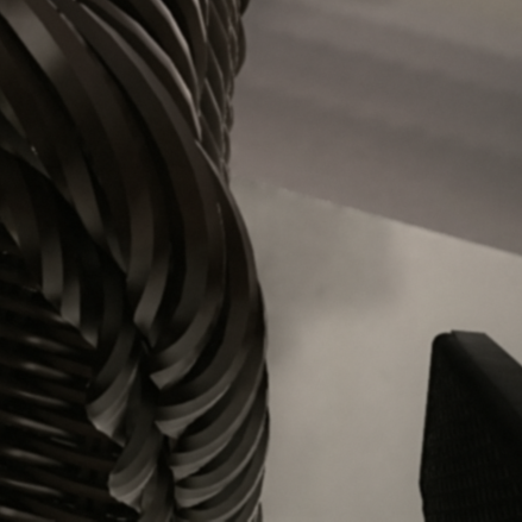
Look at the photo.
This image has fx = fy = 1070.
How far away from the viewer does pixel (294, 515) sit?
8.8 inches
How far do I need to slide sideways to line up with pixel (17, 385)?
Left 1.5 inches
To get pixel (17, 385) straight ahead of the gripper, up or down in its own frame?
Down
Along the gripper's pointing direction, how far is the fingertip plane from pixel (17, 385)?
3.2 inches
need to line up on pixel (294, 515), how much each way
Right 0.7 inches and down 3.2 inches
